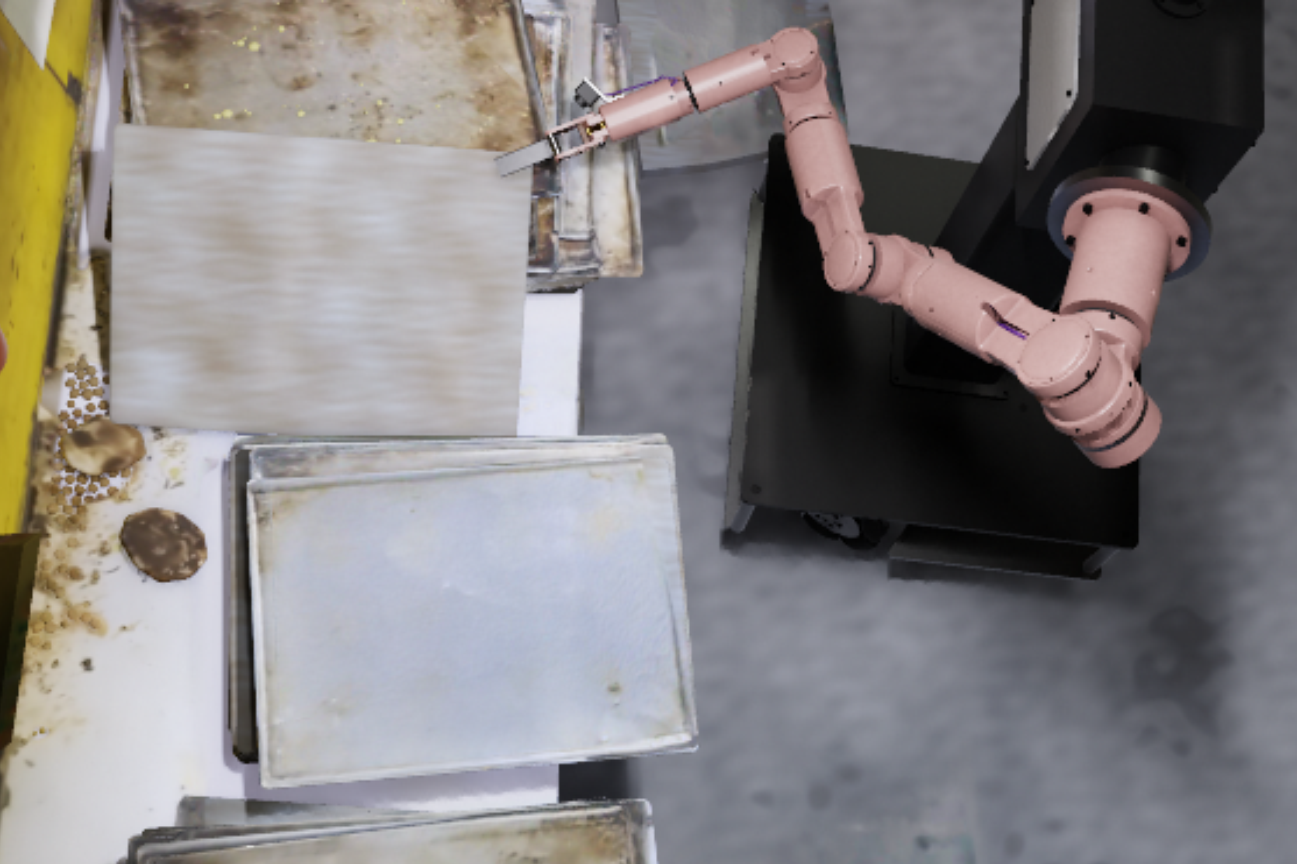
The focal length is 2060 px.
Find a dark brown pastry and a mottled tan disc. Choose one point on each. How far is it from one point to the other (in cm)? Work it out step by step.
Dark brown pastry: at (173, 557), depth ≈ 213.5 cm
Mottled tan disc: at (112, 448), depth ≈ 215.3 cm
Offset in the image plane ≈ 13.3 cm
Depth offset = 215.3 - 213.5 = 1.8 cm
Straight-line distance = √(offset in the image plane² + depth offset²) = √(13.3² + 1.8²) = 13.4 cm
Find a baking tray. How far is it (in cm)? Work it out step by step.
Position in the image: (280, 310)
Edges: (111, 274), (525, 298)
Size in pixels = √((525 - 111)² + (298 - 274)²) = 415 px
Physical size ≈ 42.9 cm
Distance from the camera = focal length × physical size / size in pixels = 2060 × 42.9 / 415 = 212.9 cm
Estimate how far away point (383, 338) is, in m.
2.202
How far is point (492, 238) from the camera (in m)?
2.214
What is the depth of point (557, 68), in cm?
232.1
